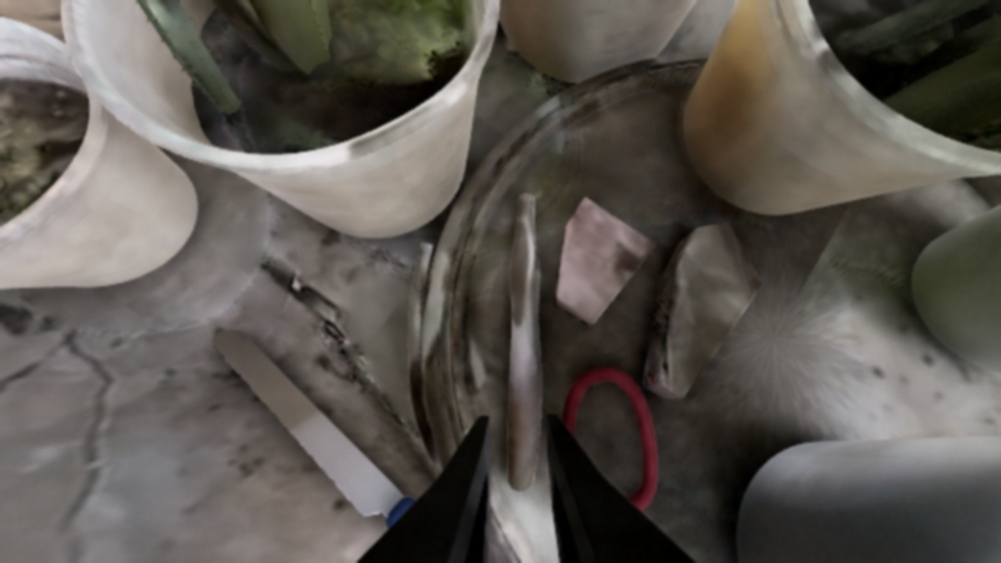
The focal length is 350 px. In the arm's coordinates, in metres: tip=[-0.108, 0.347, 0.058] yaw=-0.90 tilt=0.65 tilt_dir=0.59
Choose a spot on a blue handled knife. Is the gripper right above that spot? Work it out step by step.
Blue handled knife: at (360, 471)
Where the gripper would land: (515, 422)
Gap right in the image ≈ -0.061 m
Gap up in the image ≈ -0.018 m
Image right, in the arm's axes = (cos(yaw), sin(yaw)) = (cos(-0.90), sin(-0.90)) = (0.622, -0.783)
Image up, in the arm's axes = (-sin(yaw), cos(yaw)) = (0.783, 0.622)
Move = gap right * image right + gap up * image up = -0.061 * (0.622, -0.783) + (-0.018) * (0.783, 0.622) = (-0.052, 0.037) m
Goal = tip + move = (-0.108, 0.347) + (-0.052, 0.037) = (-0.160, 0.384) m
Length of the move = sqrt((-0.052)^2 + 0.037^2) = 0.064 m
Lined up (within 0.02 m)? 0.064 >= 0.02, so no
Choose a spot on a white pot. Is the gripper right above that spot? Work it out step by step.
White pot: at (307, 52)
Where the gripper would land: (515, 422)
Gap right in the image ≈ -0.067 m
Gap up in the image ≈ 0.122 m
Image right, in the arm's axes = (cos(yaw), sin(yaw)) = (cos(-0.90), sin(-0.90)) = (0.622, -0.783)
Image up, in the arm's axes = (-sin(yaw), cos(yaw)) = (0.783, 0.622)
Move = gap right * image right + gap up * image up = -0.067 * (0.622, -0.783) + 0.122 * (0.783, 0.622) = (0.054, 0.128) m
Goal = tip + move = (-0.108, 0.347) + (0.054, 0.128) = (-0.054, 0.475) m
Length of the move = sqrt(0.054^2 + 0.128^2) = 0.139 m
Lined up (within 0.02 m)? 0.139 >= 0.02, so no
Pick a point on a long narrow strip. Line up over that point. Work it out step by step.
Long narrow strip: at (524, 265)
Where the gripper would land: (515, 422)
Gap right in the image ≈ 0.005 m
Gap up in the image ≈ 0.058 m
Image right, in the arm's axes = (cos(yaw), sin(yaw)) = (cos(-0.90), sin(-0.90)) = (0.622, -0.783)
Image up, in the arm's axes = (-sin(yaw), cos(yaw)) = (0.783, 0.622)
Move = gap right * image right + gap up * image up = 0.005 * (0.622, -0.783) + 0.058 * (0.783, 0.622) = (0.049, 0.032) m
Goal = tip + move = (-0.108, 0.347) + (0.049, 0.032) = (-0.059, 0.379) m
Length of the move = sqrt(0.049^2 + 0.032^2) = 0.059 m
Lined up before moving (within 0.02 m)? 0.059 >= 0.02, so no
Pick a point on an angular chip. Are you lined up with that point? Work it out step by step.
Angular chip: at (704, 261)
Where the gripper would land: (515, 422)
Gap right in the image ≈ 0.074 m
Gap up in the image ≈ 0.056 m
Image right, in the arm's axes = (cos(yaw), sin(yaw)) = (cos(-0.90), sin(-0.90)) = (0.622, -0.783)
Image up, in the arm's axes = (-sin(yaw), cos(yaw)) = (0.783, 0.622)
Move = gap right * image right + gap up * image up = 0.074 * (0.622, -0.783) + 0.056 * (0.783, 0.622) = (0.090, -0.023) m
Goal = tip + move = (-0.108, 0.347) + (0.090, -0.023) = (-0.018, 0.324) m
Length of the move = sqrt(0.090^2 + (-0.023)^2) = 0.093 m
Lined up (within 0.02 m)? 0.093 >= 0.02, so no
